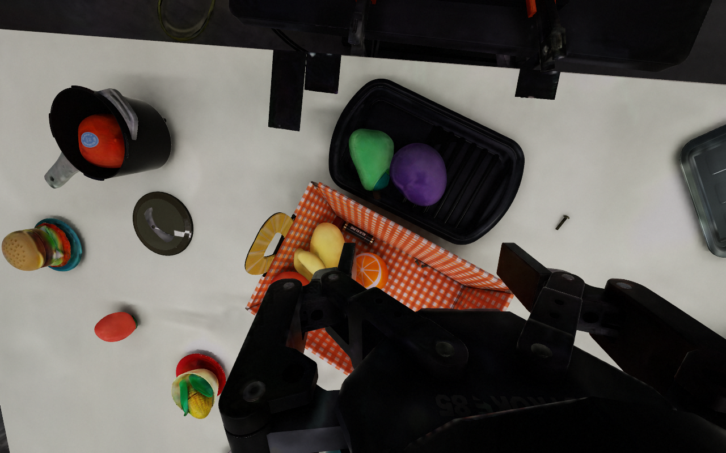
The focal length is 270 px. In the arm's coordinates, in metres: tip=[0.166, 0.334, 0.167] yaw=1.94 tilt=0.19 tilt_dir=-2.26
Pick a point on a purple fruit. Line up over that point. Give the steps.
Purple fruit: pixel (415, 162)
Spot straight below the gripper: (407, 206)
Error right in the picture ≈ 0.005 m
Error up in the picture ≈ 0.061 m
Picture right, in the arm's axes = (cos(yaw), sin(yaw)) = (cos(1.94), sin(1.94)) = (-0.361, 0.933)
Picture up, in the arm's axes = (-sin(yaw), cos(yaw)) = (-0.933, -0.361)
Move = error right · picture right + error up · picture up = 0.005 · (-0.361, 0.933) + 0.061 · (-0.933, -0.361) = (-0.059, -0.017) m
Goal = tip + move = (0.166, 0.334) + (-0.059, -0.017) = (0.107, 0.317) m
Distance to move = √((-0.059)² + (-0.017)²) = 0.061 m
Lined up before the move (within 0.02 m)? 0.061 ≥ 0.02, so no
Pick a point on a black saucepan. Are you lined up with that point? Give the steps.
Black saucepan: pixel (135, 129)
Spot straight below the gripper: (407, 206)
Error right in the picture ≈ -0.354 m
Error up in the picture ≈ 0.109 m
Picture right, in the arm's axes = (cos(yaw), sin(yaw)) = (cos(1.94), sin(1.94)) = (-0.361, 0.933)
Picture up, in the arm's axes = (-sin(yaw), cos(yaw)) = (-0.933, -0.361)
Move = error right · picture right + error up · picture up = -0.354 · (-0.361, 0.933) + 0.109 · (-0.933, -0.361) = (0.026, -0.370) m
Goal = tip + move = (0.166, 0.334) + (0.026, -0.370) = (0.192, -0.036) m
Distance to move = √(0.026² + (-0.370)²) = 0.371 m
Lined up (within 0.02 m)? 0.371 ≥ 0.02, so no
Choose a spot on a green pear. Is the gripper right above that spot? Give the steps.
Green pear: pixel (368, 155)
Spot straight below the gripper: (407, 206)
Error right in the picture ≈ -0.052 m
Error up in the picture ≈ 0.071 m
Picture right, in the arm's axes = (cos(yaw), sin(yaw)) = (cos(1.94), sin(1.94)) = (-0.361, 0.933)
Picture up, in the arm's axes = (-sin(yaw), cos(yaw)) = (-0.933, -0.361)
Move = error right · picture right + error up · picture up = -0.052 · (-0.361, 0.933) + 0.071 · (-0.933, -0.361) = (-0.047, -0.074) m
Goal = tip + move = (0.166, 0.334) + (-0.047, -0.074) = (0.119, 0.260) m
Distance to move = √((-0.047)² + (-0.074)²) = 0.088 m
Lined up (within 0.02 m)? 0.088 ≥ 0.02, so no
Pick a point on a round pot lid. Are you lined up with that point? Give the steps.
Round pot lid: pixel (173, 228)
Spot straight below the gripper: (407, 206)
Error right in the picture ≈ -0.385 m
Error up in the picture ≈ -0.037 m
Picture right, in the arm's axes = (cos(yaw), sin(yaw)) = (cos(1.94), sin(1.94)) = (-0.361, 0.933)
Picture up, in the arm's axes = (-sin(yaw), cos(yaw)) = (-0.933, -0.361)
Move = error right · picture right + error up · picture up = -0.385 · (-0.361, 0.933) + (-0.037) · (-0.933, -0.361) = (0.174, -0.346) m
Goal = tip + move = (0.166, 0.334) + (0.174, -0.346) = (0.340, -0.012) m
Distance to move = √(0.174² + (-0.346)²) = 0.387 m
Lined up (within 0.02 m)? 0.387 ≥ 0.02, so no
